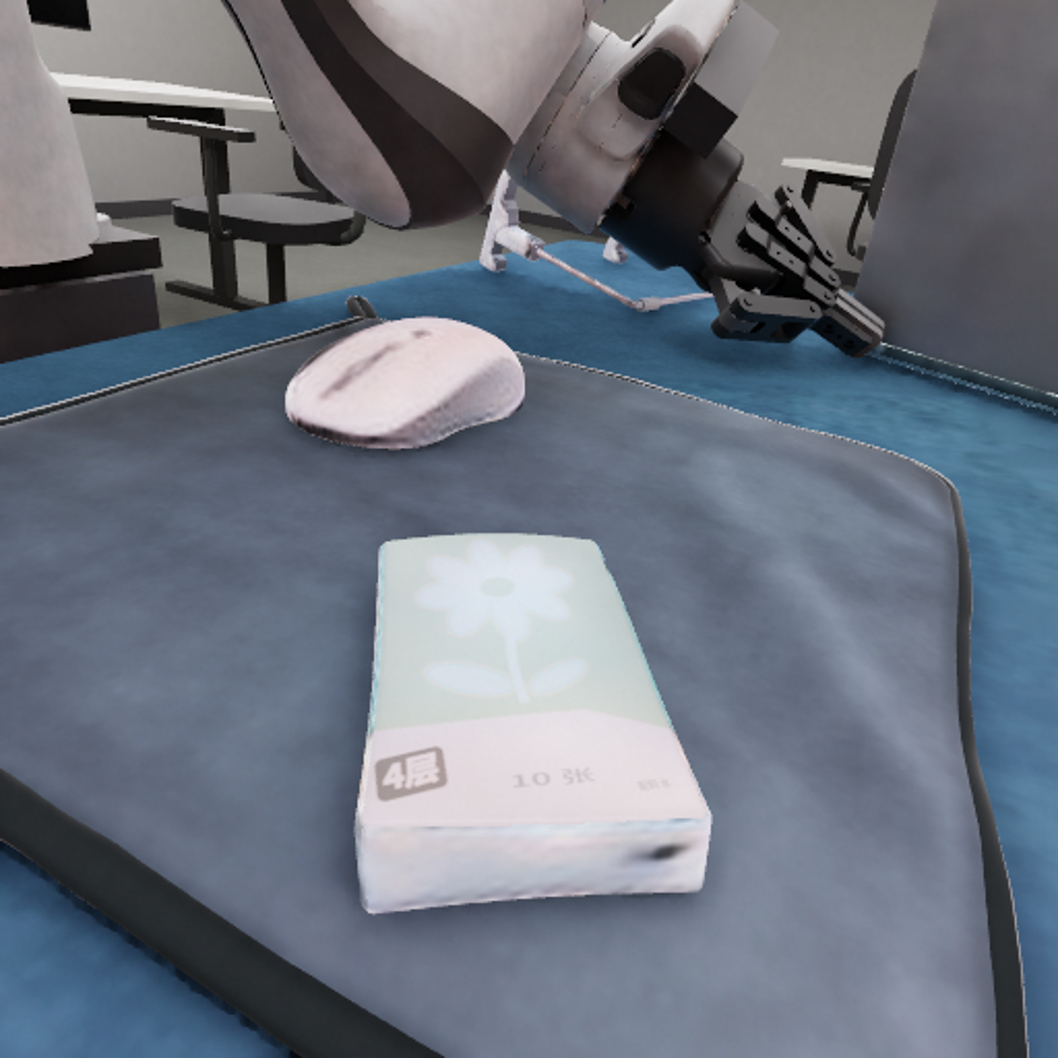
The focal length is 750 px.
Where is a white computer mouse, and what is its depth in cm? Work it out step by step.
Position in the image: (356, 385)
Edge pixels: (289, 383), (524, 383)
Size in pixels = 524 - 289 = 235 px
True size ≈ 8.7 cm
Distance from the camera = focal length · true size / size in pixels = 750 · 8.7 / 235 = 27.8 cm
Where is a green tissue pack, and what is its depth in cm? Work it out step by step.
Position in the image: (542, 736)
Edge pixels: (367, 727), (665, 707)
Size in pixels = √((665 - 367)² + (727 - 707)²) = 299 px
True size ≈ 5.2 cm
Distance from the camera = focal length · true size / size in pixels = 750 · 5.2 / 299 = 13.0 cm
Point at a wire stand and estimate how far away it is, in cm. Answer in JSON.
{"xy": [534, 251], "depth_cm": 54.2}
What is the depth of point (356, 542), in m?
0.204
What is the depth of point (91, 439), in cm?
24.0
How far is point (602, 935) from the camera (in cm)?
11.5
